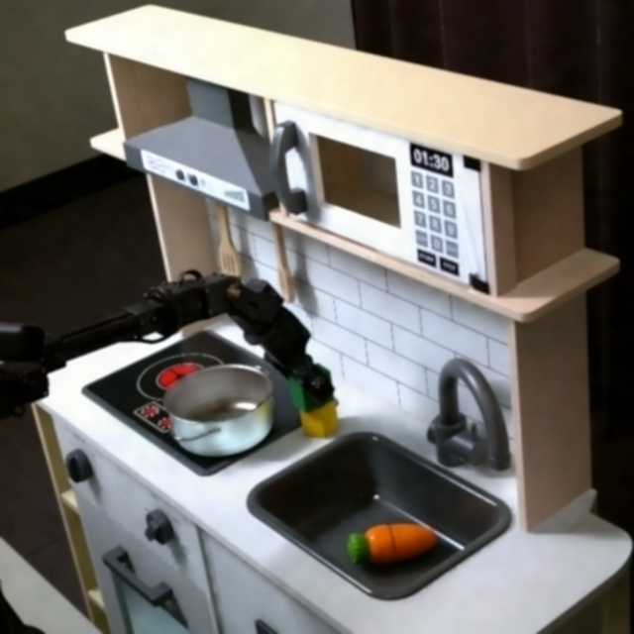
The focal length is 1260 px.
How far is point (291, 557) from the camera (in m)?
1.21
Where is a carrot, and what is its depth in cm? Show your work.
Location: (404, 547)
Edges: (411, 525), (416, 555)
Span in pixels = √((416 - 411)² + (555 - 525)²) = 30 px
Actual span ≈ 3.0 cm
Depth = focal length · actual span / span in pixels = 1260 · 3.0 / 30 = 126.0 cm
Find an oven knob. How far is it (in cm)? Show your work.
Location: (154, 521)
Edges: (147, 526), (173, 526)
Span in pixels = 173 - 147 = 26 px
Actual span ≈ 2.7 cm
Depth = focal length · actual span / span in pixels = 1260 · 2.7 / 26 = 130.8 cm
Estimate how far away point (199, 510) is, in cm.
129.3
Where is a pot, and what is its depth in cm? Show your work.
Location: (220, 413)
Edges: (166, 410), (272, 410)
Span in pixels = 272 - 166 = 106 px
Actual span ≈ 11.5 cm
Depth = focal length · actual span / span in pixels = 1260 · 11.5 / 106 = 136.7 cm
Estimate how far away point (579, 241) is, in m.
1.11
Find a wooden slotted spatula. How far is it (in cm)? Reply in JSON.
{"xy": [227, 260], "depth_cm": 155.1}
